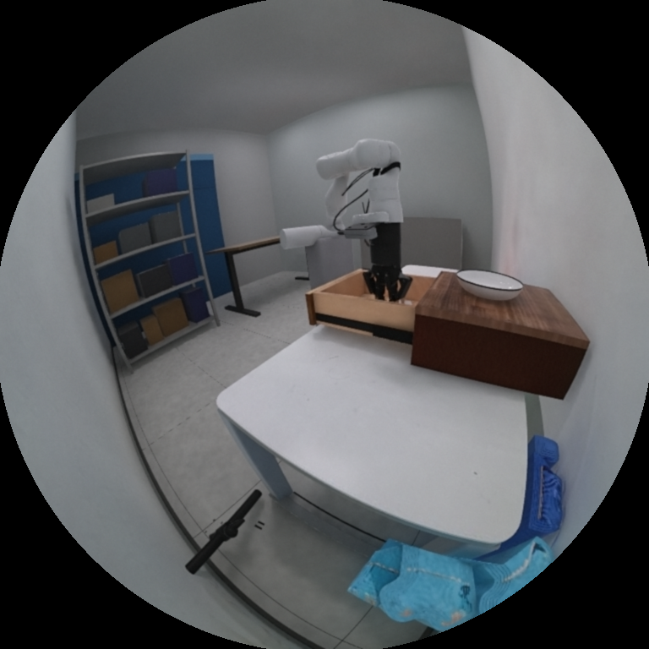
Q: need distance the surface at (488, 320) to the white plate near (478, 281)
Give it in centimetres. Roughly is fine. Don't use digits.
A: Twenty-three centimetres
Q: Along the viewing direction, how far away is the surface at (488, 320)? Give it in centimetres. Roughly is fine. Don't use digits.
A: Thirty-three centimetres
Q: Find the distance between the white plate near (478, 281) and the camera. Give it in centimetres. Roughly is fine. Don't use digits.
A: Fifty centimetres
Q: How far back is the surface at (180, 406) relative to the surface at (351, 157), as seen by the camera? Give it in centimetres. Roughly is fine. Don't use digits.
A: Sixty-four centimetres
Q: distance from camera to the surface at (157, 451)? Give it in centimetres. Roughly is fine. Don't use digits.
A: Seventy-nine centimetres
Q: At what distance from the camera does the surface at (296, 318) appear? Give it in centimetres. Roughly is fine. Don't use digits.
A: Two hundred ten centimetres
